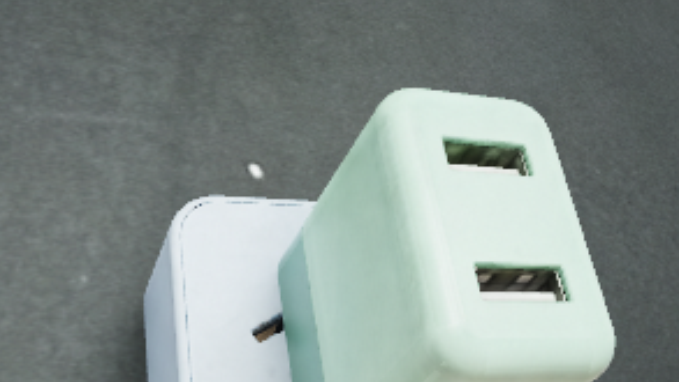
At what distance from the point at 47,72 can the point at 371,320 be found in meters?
0.10

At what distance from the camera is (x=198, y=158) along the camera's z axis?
20.5 cm

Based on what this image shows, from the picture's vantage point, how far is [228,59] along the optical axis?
8.69 inches

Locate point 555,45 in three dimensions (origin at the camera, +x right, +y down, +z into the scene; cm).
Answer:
(5.6, -3.8, 26.2)

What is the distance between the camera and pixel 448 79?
0.791 feet

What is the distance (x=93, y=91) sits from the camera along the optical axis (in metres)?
0.20

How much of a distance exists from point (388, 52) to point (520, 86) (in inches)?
1.39

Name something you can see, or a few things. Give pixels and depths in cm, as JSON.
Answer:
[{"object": "green plug", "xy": [406, 248], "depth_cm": 12.1}]

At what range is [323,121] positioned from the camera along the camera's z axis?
0.22 meters

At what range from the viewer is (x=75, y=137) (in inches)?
7.79

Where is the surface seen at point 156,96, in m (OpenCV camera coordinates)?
(-0.036, -0.019, 0.209)

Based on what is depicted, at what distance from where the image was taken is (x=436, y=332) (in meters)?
0.11

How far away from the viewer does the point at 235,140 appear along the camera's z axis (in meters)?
0.21
